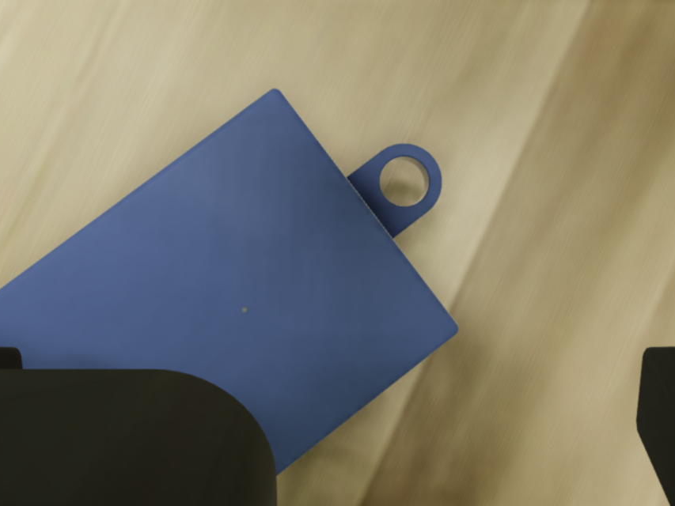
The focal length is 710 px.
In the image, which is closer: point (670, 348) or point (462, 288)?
point (670, 348)

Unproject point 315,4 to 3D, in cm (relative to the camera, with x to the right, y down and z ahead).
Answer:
(-0.7, -7.4, 21.1)

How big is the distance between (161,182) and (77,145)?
0.187 ft

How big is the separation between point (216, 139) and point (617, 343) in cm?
13.7

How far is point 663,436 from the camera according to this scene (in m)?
0.10

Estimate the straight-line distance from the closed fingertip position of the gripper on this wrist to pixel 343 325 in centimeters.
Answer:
5.0

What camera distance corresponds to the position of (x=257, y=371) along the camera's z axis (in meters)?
0.16

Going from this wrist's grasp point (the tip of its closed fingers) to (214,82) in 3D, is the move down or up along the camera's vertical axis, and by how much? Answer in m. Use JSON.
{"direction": "up", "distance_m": 0.072}

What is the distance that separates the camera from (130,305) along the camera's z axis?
0.528ft

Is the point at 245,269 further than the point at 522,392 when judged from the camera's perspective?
No

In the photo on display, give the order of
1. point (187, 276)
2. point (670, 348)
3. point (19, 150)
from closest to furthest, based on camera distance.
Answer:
point (670, 348) < point (187, 276) < point (19, 150)

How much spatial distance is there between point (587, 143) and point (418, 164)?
0.07 m

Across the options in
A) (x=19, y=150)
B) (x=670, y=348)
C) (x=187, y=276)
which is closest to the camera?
(x=670, y=348)

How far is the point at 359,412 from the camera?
0.21m

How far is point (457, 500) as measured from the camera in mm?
212

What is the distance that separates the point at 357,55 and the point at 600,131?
78 millimetres

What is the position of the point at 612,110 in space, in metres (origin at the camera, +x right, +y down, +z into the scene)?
(0.085, -0.044, 0.217)

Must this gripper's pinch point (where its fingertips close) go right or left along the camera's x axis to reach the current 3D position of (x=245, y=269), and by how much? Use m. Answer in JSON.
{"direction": "left", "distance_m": 0.020}

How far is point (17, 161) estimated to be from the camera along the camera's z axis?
203 millimetres

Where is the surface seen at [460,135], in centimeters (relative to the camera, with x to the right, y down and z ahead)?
(3.7, -3.5, 21.4)

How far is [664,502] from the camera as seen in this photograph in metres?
0.22

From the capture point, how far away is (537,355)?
214 millimetres

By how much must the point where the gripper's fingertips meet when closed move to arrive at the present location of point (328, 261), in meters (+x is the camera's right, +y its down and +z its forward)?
(-0.001, -0.020, 0.050)

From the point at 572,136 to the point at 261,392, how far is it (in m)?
0.12

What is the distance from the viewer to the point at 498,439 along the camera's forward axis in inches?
8.38

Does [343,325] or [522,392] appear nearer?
[343,325]

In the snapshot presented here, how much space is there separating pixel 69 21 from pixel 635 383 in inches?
7.88
